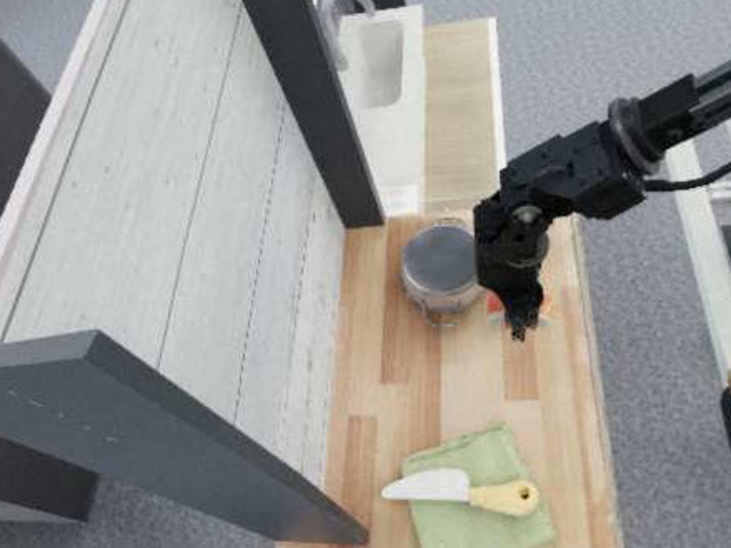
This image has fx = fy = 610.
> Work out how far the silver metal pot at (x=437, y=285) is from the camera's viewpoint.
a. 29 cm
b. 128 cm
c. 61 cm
c. 61 cm
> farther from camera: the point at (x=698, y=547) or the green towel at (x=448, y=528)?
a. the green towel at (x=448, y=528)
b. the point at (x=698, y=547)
b. the point at (x=698, y=547)
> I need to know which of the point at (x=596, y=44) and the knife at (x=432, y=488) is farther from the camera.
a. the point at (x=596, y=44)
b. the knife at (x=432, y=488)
a. the point at (x=596, y=44)
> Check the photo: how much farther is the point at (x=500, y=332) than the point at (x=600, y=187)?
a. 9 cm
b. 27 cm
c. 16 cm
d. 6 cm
b. 27 cm
